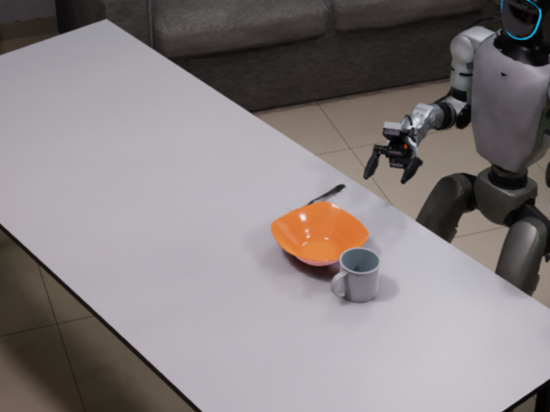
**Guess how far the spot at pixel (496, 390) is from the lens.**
2.32m

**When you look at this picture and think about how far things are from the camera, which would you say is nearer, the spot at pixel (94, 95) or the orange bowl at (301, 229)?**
the orange bowl at (301, 229)

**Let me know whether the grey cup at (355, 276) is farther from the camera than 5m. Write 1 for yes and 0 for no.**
0

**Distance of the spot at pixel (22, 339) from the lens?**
3.51m

